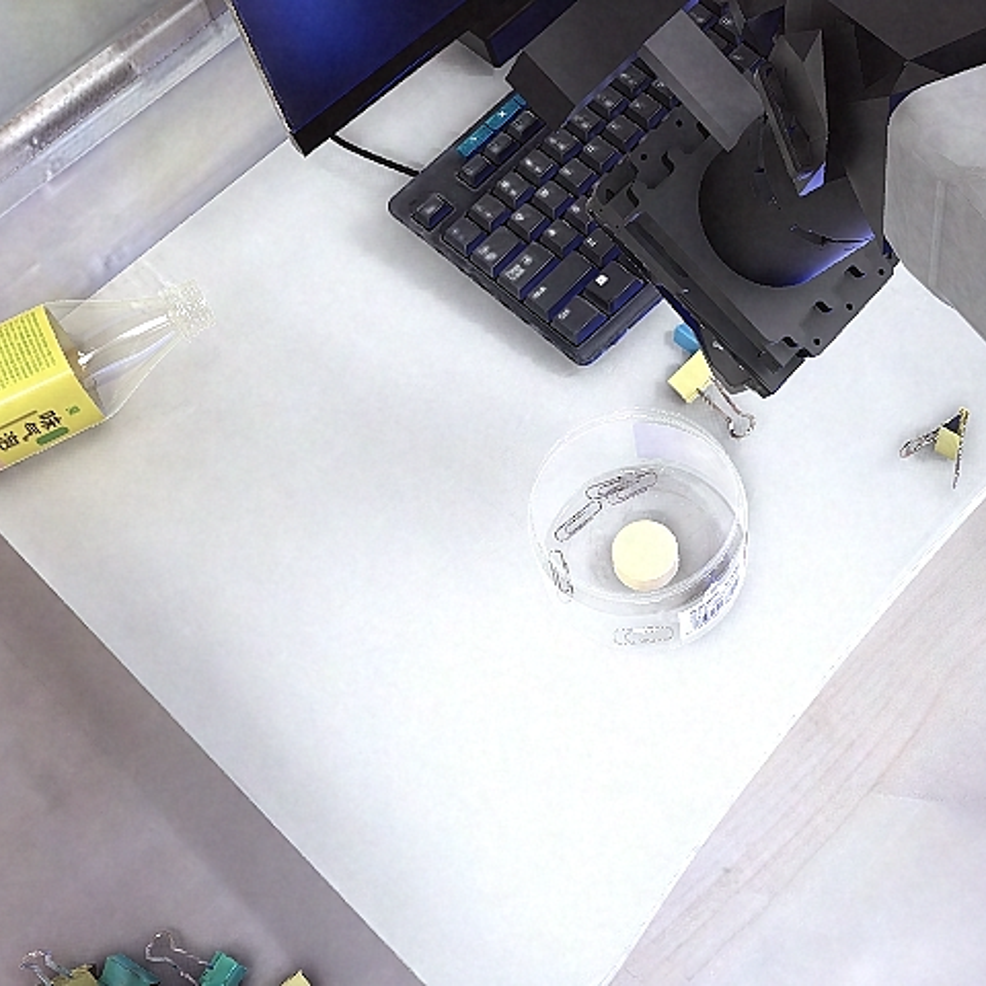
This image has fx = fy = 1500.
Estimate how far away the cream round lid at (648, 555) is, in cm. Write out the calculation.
Actual span ≈ 3.1 cm
Edges: (612, 555), (677, 555)
Span in the image = 677 - 612 = 65 px
Distance from the camera = focal length * actual span / span in the image = 1500 * 3.1 / 65 = 71.5 cm
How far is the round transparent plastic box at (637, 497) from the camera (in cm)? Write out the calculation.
Actual span ≈ 11.5 cm
Edges: (637, 406), (637, 652)
Span in the image = 652 - 406 = 246 px
Distance from the camera = focal length * actual span / span in the image = 1500 * 11.5 / 246 = 70.1 cm
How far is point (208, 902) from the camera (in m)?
0.73
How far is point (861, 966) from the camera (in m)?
0.70
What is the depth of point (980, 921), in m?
0.70
